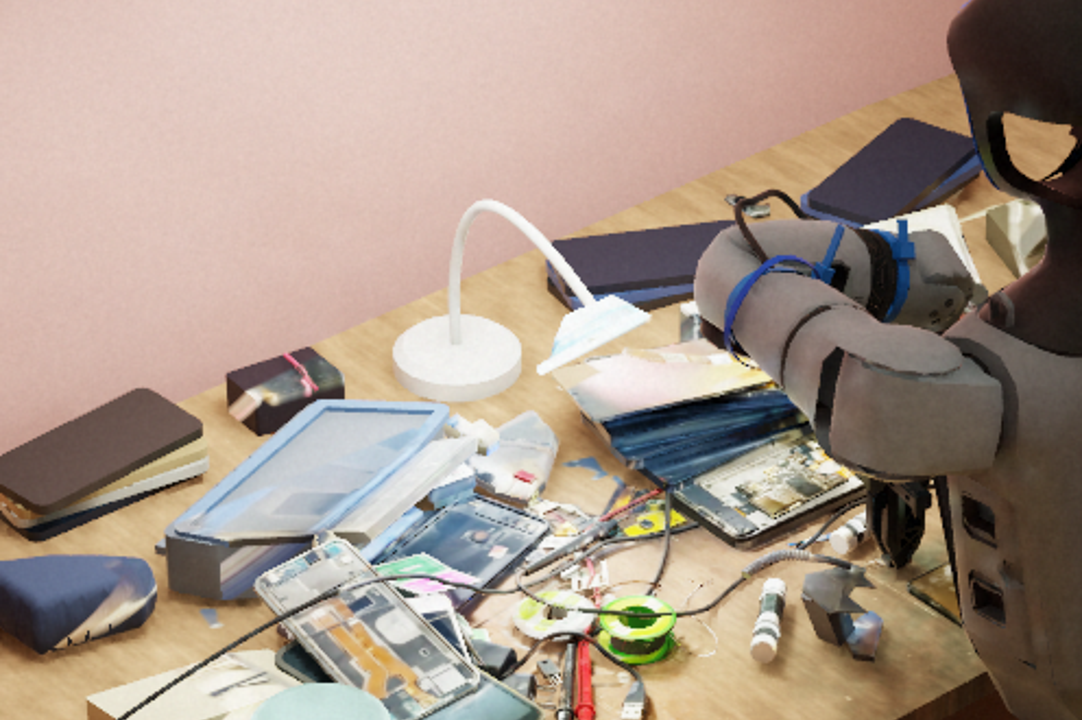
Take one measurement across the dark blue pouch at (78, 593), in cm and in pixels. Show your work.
Real size ~ 5.9 cm
Edge pixels: (78, 554), (78, 645)
Apparent size = 645 - 554 = 91 px
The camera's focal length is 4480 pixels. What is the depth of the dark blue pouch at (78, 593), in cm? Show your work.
Distance = focal length * real size / apparent size = 4480 * 5.9 / 91 = 290.5 cm
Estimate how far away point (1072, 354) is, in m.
2.534
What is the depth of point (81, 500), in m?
2.978
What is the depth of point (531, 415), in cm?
306.8
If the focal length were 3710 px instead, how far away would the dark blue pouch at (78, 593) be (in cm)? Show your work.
Distance = focal length * real size / apparent size = 3710 * 5.9 / 91 = 240.5 cm
